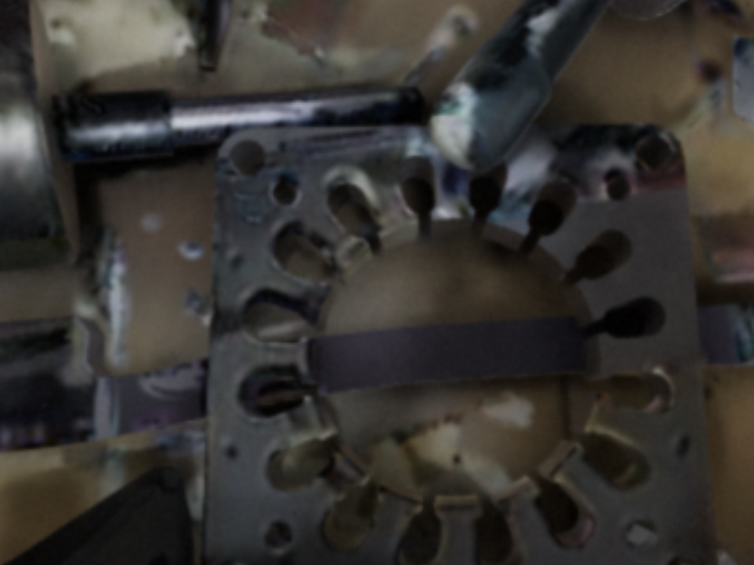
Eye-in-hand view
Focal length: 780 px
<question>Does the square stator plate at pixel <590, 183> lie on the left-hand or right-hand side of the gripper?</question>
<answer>For the square stator plate, it's right.</answer>
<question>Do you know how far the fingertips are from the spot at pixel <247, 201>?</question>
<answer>5.9 centimetres from the fingertips.</answer>
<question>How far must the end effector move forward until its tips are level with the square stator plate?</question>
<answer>2.9 centimetres along the approach axis.</answer>
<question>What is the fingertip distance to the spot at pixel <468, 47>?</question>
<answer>Something like 8.2 centimetres.</answer>
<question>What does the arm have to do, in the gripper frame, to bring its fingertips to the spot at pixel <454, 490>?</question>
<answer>Shift 0.5 centimetres left, 1.1 centimetres down and 1.3 centimetres forward.</answer>
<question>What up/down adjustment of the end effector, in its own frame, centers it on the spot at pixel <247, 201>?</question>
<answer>You'd move 3.7 centimetres up.</answer>
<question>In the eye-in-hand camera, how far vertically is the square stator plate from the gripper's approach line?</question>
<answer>A correction of 3.9 centimetres up.</answer>
